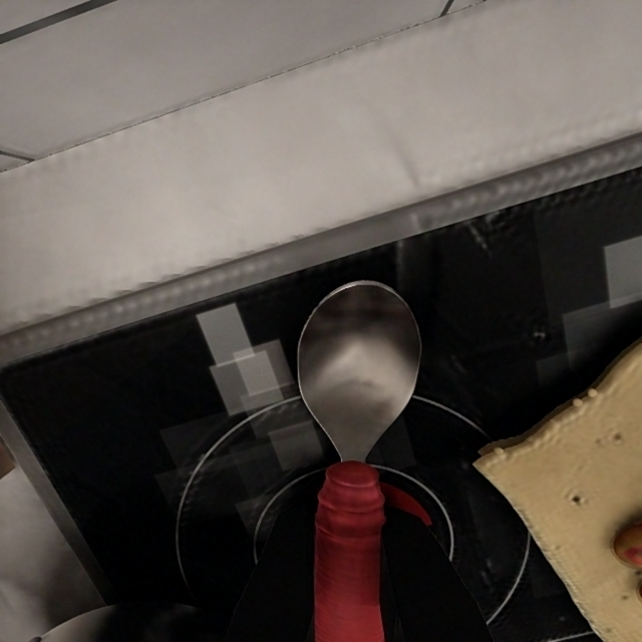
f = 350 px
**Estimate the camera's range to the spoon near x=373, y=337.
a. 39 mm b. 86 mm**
b

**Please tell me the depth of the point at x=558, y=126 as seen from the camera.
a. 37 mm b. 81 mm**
b

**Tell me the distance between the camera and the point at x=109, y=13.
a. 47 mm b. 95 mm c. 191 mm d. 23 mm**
a

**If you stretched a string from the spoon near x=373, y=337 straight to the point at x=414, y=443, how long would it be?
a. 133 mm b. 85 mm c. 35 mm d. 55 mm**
c

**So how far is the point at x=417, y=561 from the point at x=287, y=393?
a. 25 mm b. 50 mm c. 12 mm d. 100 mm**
b

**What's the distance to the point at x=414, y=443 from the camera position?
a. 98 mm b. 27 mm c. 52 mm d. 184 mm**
a

